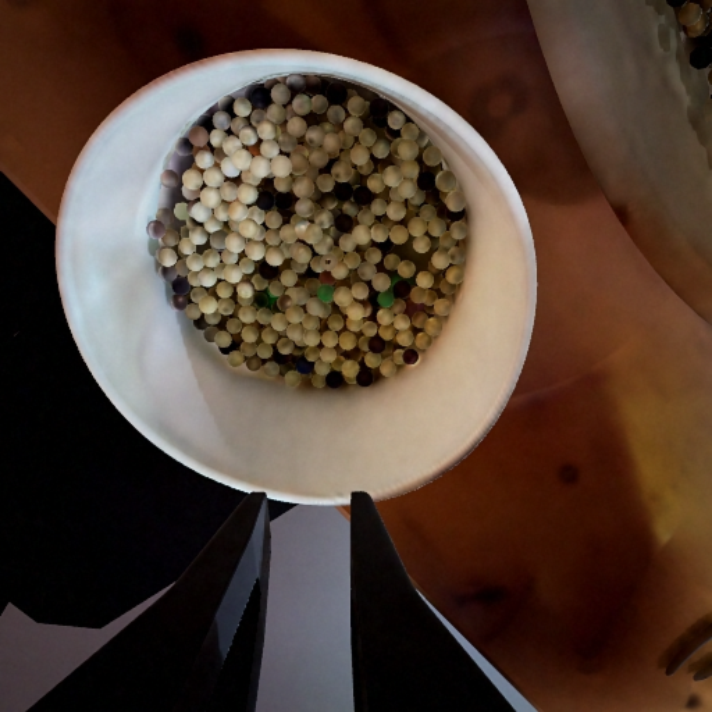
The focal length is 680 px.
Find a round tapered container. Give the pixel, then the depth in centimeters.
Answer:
(435, 234), 21.2 centimeters

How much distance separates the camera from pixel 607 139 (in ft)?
0.567

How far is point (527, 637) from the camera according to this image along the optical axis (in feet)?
1.056

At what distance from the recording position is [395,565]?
9.4cm

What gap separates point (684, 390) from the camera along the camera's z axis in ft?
0.868

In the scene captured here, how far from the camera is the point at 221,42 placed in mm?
211

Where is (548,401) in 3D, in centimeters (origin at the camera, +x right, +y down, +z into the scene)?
(7.5, 1.8, 26.7)

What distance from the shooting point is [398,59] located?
21.3 centimetres

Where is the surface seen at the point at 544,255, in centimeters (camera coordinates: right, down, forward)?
(6.6, -3.6, 24.1)

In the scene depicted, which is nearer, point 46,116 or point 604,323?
point 46,116

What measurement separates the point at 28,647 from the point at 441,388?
141.8cm

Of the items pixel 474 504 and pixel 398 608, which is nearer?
pixel 398 608

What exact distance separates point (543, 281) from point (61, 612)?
3.042 ft

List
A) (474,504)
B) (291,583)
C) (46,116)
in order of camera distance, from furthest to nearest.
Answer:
(291,583) > (474,504) > (46,116)

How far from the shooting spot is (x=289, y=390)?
0.767ft

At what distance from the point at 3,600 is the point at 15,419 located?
0.323 m

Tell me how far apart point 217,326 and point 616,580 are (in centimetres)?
21.2

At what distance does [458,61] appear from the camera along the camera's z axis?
0.701 feet
